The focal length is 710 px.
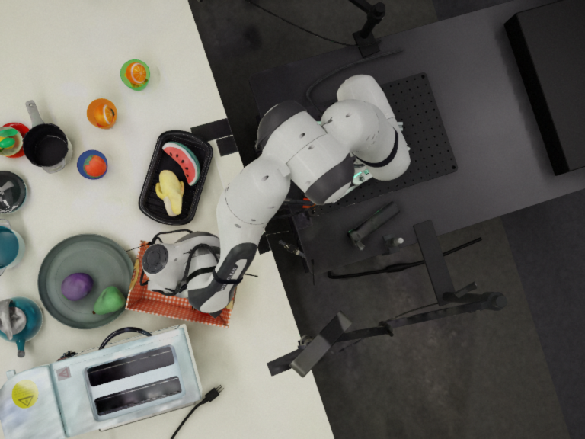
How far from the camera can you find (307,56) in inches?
110.99

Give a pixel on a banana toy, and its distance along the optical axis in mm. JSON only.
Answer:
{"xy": [171, 185], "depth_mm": 1870}

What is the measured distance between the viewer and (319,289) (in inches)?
107.75

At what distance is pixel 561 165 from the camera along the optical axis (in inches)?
79.73

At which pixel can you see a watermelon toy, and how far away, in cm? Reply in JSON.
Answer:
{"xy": [186, 154], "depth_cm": 188.8}

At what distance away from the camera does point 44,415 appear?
163.6cm

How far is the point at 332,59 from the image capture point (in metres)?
2.04

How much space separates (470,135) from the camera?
2.07m

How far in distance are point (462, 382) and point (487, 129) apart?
3.756 feet

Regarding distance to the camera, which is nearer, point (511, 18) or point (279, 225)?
point (511, 18)

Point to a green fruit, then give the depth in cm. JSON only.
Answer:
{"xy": [112, 299], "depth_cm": 181.5}

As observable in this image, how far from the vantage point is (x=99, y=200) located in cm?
190.3

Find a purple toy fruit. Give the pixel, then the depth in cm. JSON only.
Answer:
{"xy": [71, 290], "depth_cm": 180.5}

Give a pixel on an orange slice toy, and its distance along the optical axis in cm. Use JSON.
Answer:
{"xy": [103, 110], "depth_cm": 182.6}

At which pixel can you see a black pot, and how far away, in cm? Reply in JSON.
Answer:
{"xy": [38, 142], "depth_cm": 189.4}

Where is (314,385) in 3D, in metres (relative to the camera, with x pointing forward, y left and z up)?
(1.925, -0.061, -0.452)

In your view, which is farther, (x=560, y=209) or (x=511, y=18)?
(x=560, y=209)

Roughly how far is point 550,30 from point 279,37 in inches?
44.52

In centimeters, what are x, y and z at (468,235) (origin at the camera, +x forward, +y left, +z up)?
(282.9, -70.4, -6.3)

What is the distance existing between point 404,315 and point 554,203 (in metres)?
0.78

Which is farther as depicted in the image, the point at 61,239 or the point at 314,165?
the point at 61,239

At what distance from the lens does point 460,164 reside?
2056 mm

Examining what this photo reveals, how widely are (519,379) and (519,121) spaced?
1.19 m
